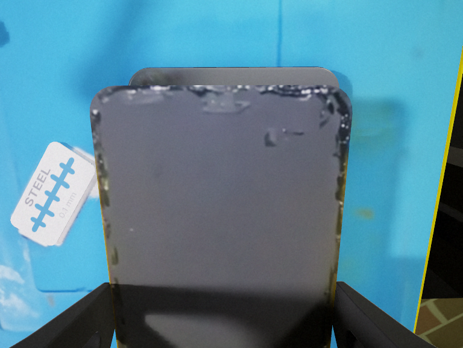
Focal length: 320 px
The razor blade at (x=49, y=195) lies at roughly 12.6cm from the camera.
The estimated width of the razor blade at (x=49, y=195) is 2.0cm.
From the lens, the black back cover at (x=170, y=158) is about 9.2cm away.
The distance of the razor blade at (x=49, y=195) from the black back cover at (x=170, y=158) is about 6.5cm.
